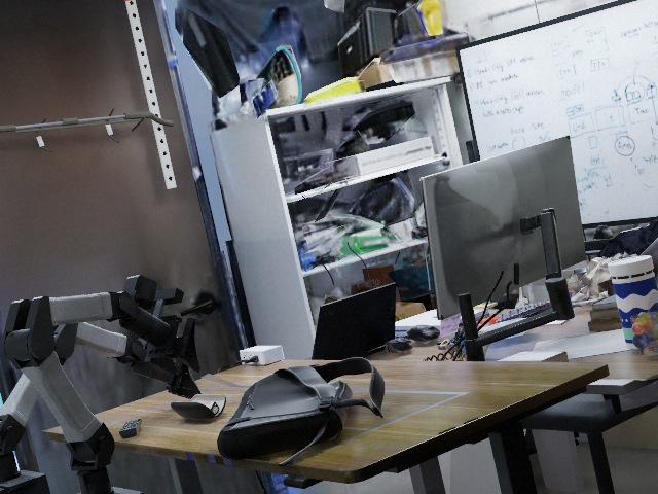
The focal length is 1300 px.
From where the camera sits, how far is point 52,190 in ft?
16.294

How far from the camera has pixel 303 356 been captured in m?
5.135

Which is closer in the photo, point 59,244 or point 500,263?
point 500,263

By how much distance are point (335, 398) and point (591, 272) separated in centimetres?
162.0

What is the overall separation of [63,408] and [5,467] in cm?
53.3

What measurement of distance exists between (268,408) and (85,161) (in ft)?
7.826

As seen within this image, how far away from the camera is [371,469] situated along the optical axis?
245.5 cm

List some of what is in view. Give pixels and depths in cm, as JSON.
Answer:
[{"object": "glasses case", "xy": [194, 406], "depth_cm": 322.9}, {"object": "black backpack", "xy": [291, 421], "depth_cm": 270.2}]

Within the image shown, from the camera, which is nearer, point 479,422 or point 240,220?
point 479,422

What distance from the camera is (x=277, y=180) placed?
5.011m

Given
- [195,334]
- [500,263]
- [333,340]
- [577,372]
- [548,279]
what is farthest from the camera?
[195,334]

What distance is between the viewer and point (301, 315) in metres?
5.081

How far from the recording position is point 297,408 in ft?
9.317

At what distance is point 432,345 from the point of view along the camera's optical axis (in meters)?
3.947

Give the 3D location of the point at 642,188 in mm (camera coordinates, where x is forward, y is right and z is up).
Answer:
(4653, 1125, 209)

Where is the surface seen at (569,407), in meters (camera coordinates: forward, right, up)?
(4.181, 0.775, -0.516)

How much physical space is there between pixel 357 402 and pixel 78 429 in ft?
1.911

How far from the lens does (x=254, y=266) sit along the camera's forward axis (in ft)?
17.338
